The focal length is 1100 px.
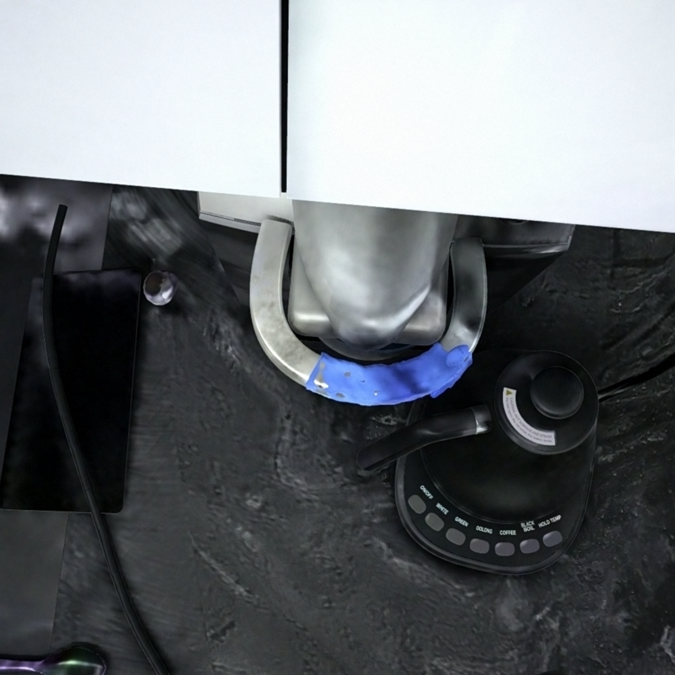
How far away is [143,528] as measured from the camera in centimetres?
93.6

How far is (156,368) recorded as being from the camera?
971 millimetres

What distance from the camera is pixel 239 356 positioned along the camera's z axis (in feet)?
3.209

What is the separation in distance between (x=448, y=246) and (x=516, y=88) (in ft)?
0.938

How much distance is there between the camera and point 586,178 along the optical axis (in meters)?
0.484

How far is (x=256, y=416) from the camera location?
3.166 ft

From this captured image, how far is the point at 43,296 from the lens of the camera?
964mm

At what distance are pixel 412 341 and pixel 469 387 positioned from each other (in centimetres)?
15.9

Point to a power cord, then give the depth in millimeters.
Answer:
[93,506], 927 millimeters

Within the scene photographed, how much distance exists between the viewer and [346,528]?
0.944 m

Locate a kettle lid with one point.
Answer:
(549,388)

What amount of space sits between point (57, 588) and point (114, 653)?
7.2 cm

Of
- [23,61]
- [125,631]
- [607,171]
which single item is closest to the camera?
[23,61]

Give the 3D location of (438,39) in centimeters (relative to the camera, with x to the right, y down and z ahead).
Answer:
(3.5, -10.3, 38.1)

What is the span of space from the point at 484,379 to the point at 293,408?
0.215 m

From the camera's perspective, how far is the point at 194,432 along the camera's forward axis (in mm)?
959

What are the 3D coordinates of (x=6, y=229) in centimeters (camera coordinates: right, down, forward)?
(-30.0, -9.8, 99.7)

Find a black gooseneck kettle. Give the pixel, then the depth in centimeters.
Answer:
(474, 483), 85.8 centimeters

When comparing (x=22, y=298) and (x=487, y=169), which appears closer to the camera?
(x=487, y=169)

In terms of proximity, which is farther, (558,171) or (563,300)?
(563,300)
